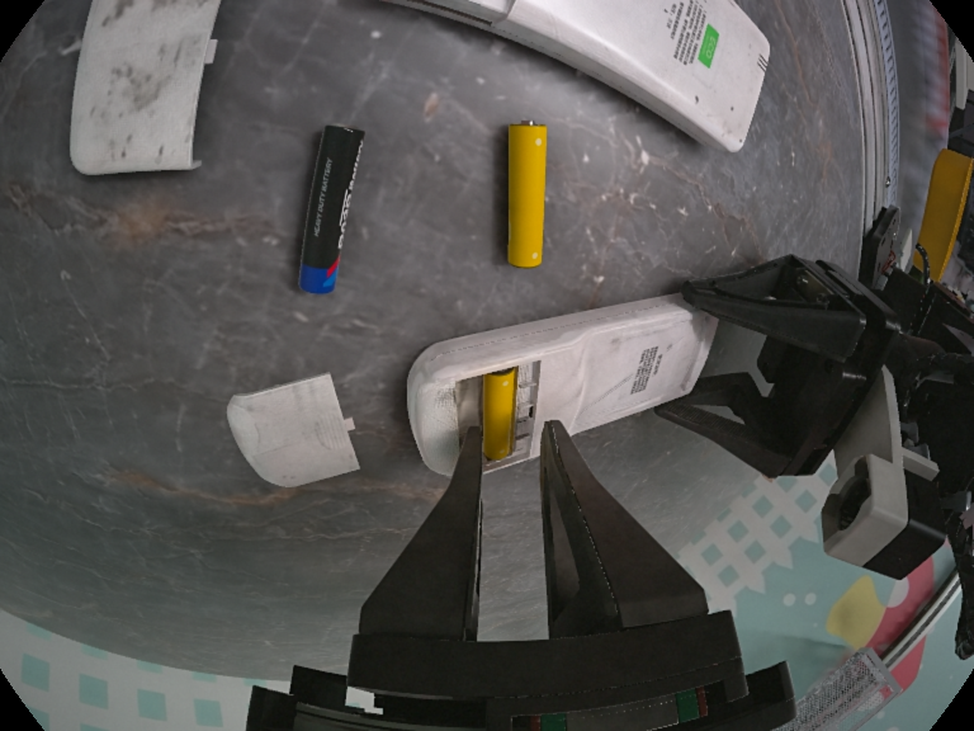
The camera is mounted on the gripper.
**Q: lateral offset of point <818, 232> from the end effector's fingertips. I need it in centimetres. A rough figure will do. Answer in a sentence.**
The side offset from the fingertips to point <818, 232> works out to 22 cm to the right.

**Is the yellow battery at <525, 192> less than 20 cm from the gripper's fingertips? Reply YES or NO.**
YES.

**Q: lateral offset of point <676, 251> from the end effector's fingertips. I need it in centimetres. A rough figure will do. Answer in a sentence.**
For the fingers to line up with point <676, 251>, the hand should shift 7 cm to the right.

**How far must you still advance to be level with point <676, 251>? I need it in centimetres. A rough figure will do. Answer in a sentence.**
The gripper's remaining advance to be level with point <676, 251> is 6 cm.

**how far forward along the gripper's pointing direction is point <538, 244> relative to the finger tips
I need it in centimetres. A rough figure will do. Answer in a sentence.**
In the gripper's forward direction, the gap from the tips to point <538, 244> measures 2 cm.

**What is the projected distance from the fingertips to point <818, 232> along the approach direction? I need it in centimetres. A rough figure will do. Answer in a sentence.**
The approach depth from the fingertips to point <818, 232> is about 12 cm.

